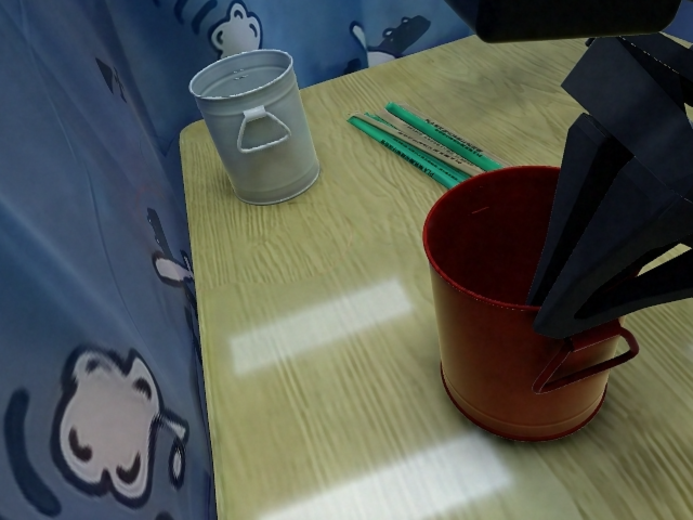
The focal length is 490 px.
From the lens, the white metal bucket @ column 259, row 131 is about 43.0 centimetres away.
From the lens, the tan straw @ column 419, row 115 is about 54.4 centimetres away.
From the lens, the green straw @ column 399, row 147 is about 50.5 centimetres away.
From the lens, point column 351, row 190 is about 47.7 centimetres away.
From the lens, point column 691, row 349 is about 29.6 centimetres away.
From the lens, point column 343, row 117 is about 58.6 centimetres away.
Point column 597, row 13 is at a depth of 9.5 centimetres.
